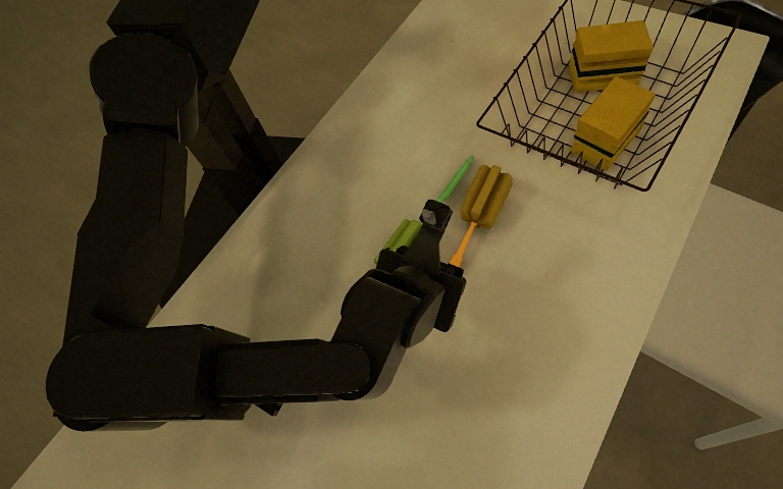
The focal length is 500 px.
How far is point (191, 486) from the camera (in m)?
0.635
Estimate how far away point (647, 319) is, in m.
0.655
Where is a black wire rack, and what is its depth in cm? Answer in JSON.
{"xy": [556, 156], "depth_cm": 69.3}
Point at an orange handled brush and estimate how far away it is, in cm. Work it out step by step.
Pixel: (498, 185)
Edge pixels: (460, 208), (493, 224)
Size in pixels = sqrt((493 - 460)^2 + (224 - 208)^2) = 37 px
True size ≈ 5.1 cm
Distance from the camera = focal length * true size / size in pixels = 500 * 5.1 / 37 = 68.9 cm
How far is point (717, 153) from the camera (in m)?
0.755
